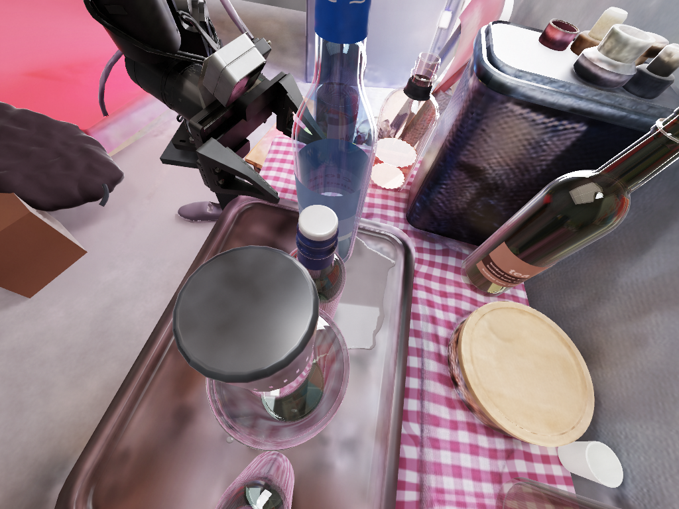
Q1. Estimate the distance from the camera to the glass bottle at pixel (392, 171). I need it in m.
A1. The depth is 0.44 metres.

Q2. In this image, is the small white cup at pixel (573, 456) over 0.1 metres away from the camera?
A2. yes

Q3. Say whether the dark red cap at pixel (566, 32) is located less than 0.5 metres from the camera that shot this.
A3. yes

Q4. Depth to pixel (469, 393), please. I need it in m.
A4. Around 0.30 metres.

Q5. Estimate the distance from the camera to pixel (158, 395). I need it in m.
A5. 0.28 metres.

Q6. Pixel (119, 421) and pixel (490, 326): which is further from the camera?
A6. The more distant is pixel (490, 326).

